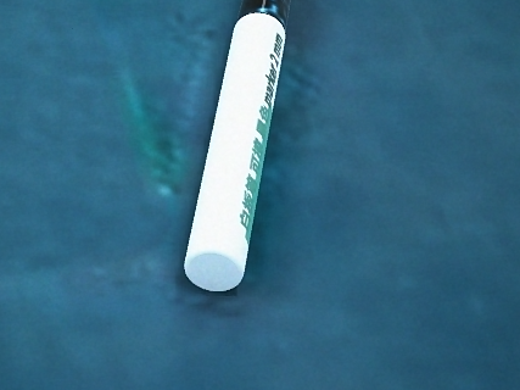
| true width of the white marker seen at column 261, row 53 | 1.5 cm. |
